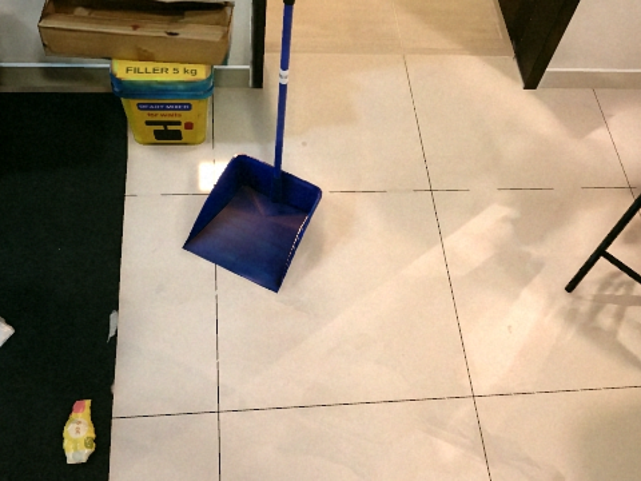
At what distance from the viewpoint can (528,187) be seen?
2098mm

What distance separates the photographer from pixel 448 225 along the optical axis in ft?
6.570

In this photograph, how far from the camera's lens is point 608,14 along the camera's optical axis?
2082 millimetres

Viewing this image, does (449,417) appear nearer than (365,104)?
Yes

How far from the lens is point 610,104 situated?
2.306m

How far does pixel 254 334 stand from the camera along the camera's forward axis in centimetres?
177.8

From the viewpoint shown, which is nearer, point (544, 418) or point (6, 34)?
point (544, 418)

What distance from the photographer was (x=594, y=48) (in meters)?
2.196

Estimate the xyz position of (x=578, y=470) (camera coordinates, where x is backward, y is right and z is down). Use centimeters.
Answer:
(-167.8, 59.1, 52.7)

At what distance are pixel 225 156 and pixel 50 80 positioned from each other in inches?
21.53

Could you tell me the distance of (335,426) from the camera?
167.9 cm

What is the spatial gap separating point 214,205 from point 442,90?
82.4 centimetres

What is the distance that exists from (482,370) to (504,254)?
34.8 cm

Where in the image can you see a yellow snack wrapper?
(82, 436)

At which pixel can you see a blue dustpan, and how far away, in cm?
(251,229), 193.1 cm

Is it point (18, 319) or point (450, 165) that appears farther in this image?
point (450, 165)

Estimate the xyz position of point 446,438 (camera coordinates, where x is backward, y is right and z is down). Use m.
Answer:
(-1.688, 0.289, 0.454)

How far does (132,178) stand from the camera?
1.982 m

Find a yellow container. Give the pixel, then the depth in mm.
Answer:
[142, 91], 1840 mm

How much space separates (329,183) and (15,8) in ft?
3.011
